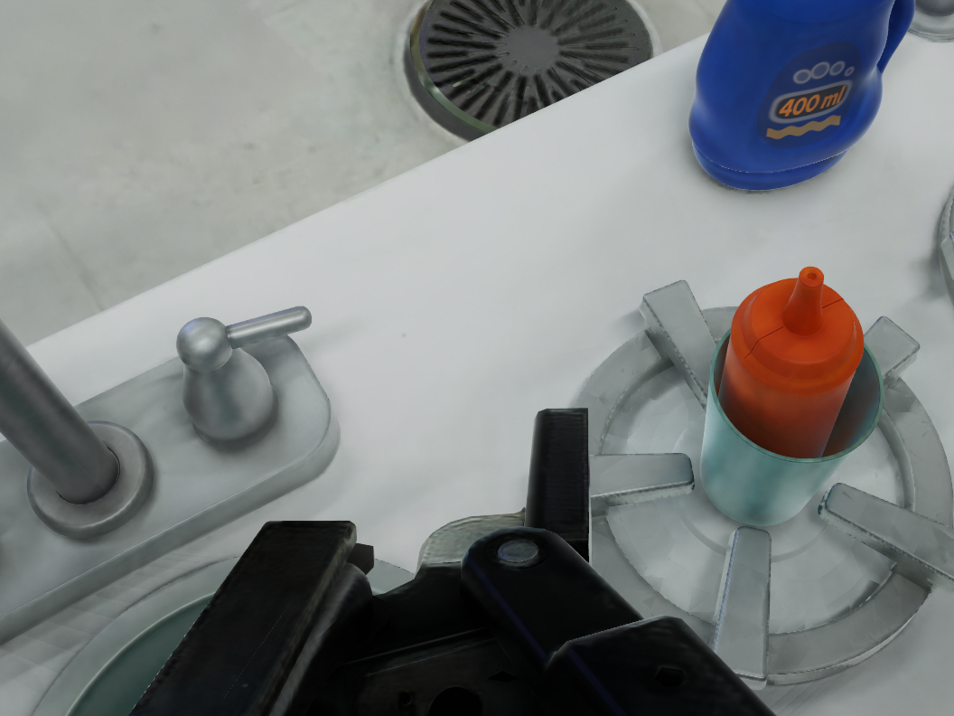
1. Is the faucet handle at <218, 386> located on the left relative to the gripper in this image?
yes
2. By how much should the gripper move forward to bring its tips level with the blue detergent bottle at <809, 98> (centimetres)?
Ignoring sideways offset, the blue detergent bottle at <809, 98> is ahead of the fingertips along the gripper's axis by 26.0 centimetres.
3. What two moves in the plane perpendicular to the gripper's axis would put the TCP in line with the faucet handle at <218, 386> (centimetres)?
To line the gripper up with the faucet handle at <218, 386> in its own frame, it should move 14.0 centimetres to the left and 6.4 centimetres down.
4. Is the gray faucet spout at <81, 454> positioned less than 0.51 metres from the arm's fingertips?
yes
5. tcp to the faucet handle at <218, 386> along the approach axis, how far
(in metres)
Measured along the approach axis, the fingertips are short of the faucet handle at <218, 386> by 0.176 metres.
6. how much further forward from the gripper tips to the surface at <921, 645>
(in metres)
The gripper's remaining advance to be level with the surface at <921, 645> is 0.165 metres.
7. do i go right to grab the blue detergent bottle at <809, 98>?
yes
